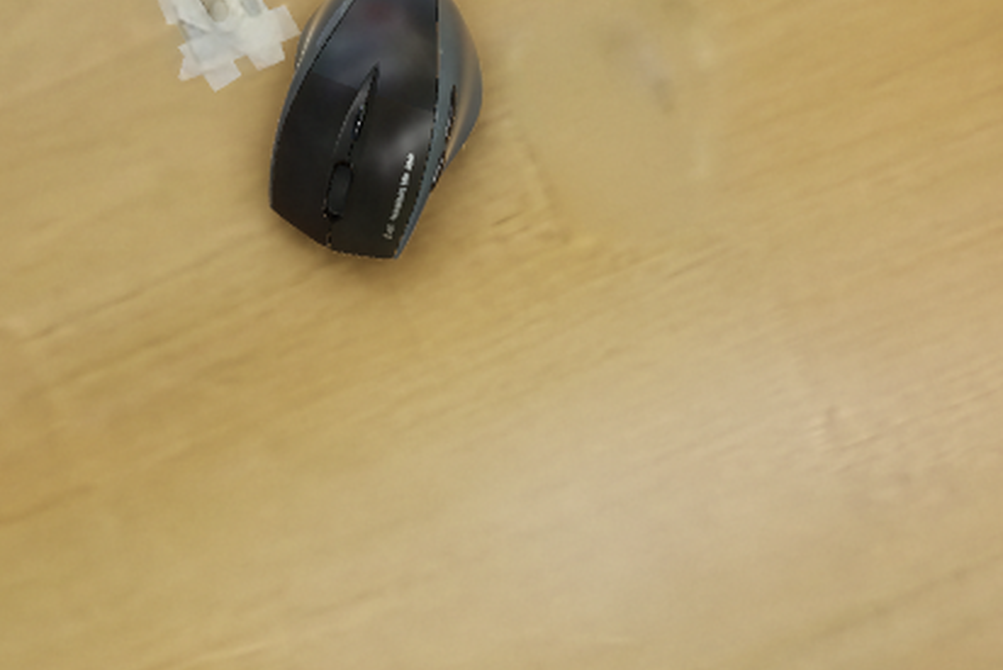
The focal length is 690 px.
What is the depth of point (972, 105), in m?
0.255
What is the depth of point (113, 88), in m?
0.267
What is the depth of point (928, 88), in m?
0.255
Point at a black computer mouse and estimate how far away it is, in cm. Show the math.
Location: (349, 147)
Opposite edges: (294, 70), (457, 151)
Span in pixels = √((457 - 294)² + (151 - 70)²) = 182 px
Physical span ≈ 6.3 cm
Depth = focal length · physical span / span in pixels = 690 · 6.3 / 182 = 23.9 cm
